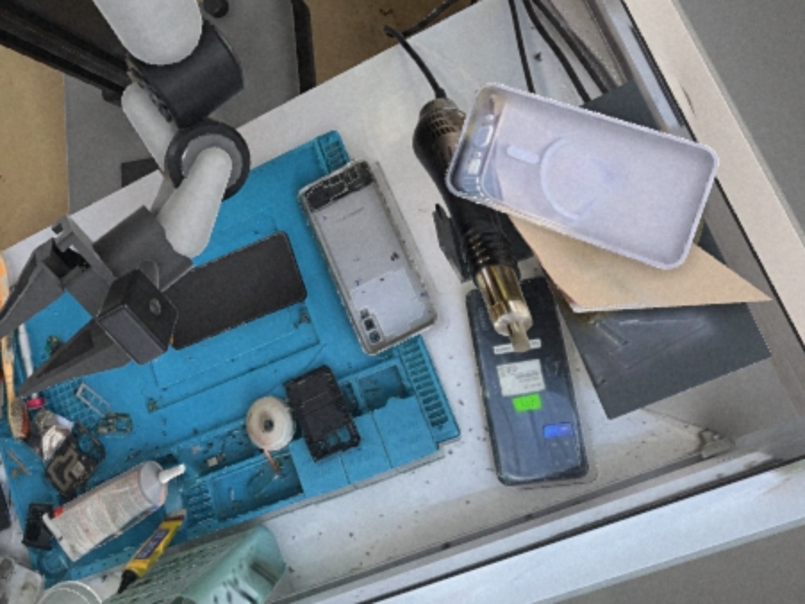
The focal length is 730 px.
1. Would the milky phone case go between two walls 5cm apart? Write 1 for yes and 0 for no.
0
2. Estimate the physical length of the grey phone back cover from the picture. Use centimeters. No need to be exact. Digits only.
17
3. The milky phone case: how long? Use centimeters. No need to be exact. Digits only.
15
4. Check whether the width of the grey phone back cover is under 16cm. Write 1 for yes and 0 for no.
1
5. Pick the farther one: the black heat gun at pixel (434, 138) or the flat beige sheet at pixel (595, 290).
black heat gun
